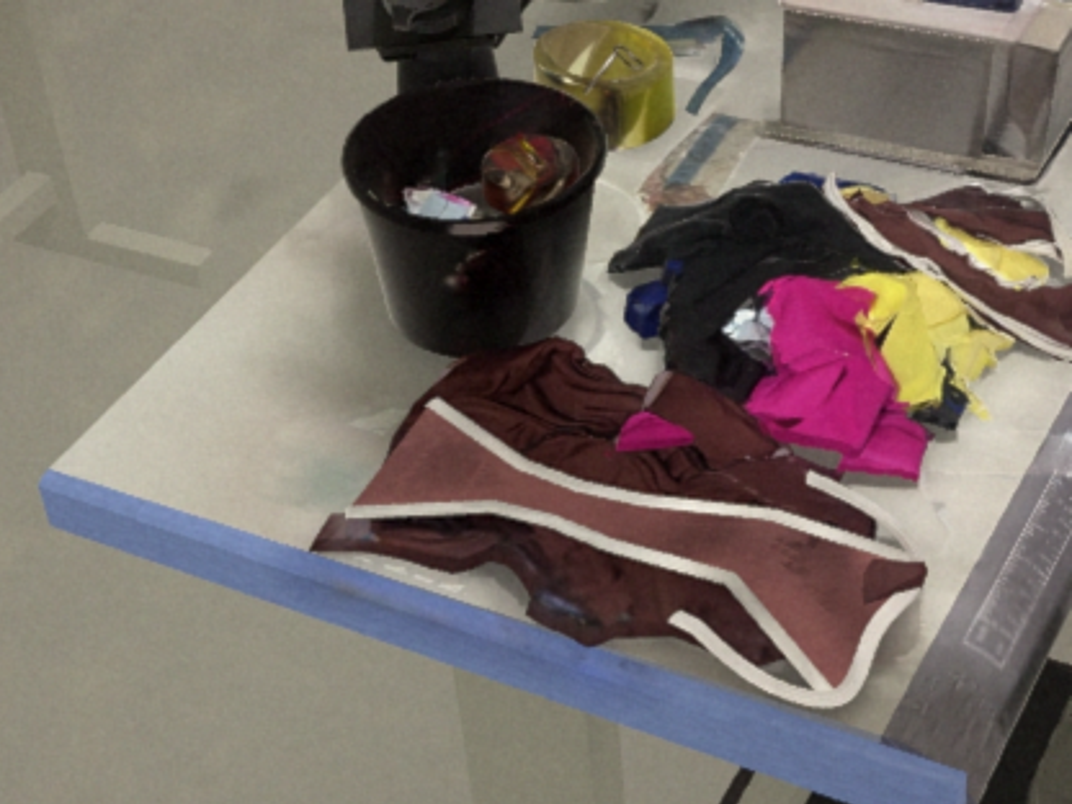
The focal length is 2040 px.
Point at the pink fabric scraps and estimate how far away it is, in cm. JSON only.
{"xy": [813, 398], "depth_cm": 110.2}
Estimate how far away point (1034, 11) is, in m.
1.249
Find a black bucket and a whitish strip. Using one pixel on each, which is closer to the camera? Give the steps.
Black bucket: pixel (452, 287), depth ≈ 117.7 cm
Whitish strip: pixel (712, 145), depth ≈ 136.8 cm
Comparison: 117.7 < 136.8
Closer: black bucket
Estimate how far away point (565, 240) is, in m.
1.180
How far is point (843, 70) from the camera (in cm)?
130.3
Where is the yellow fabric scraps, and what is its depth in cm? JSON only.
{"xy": [903, 341], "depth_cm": 113.2}
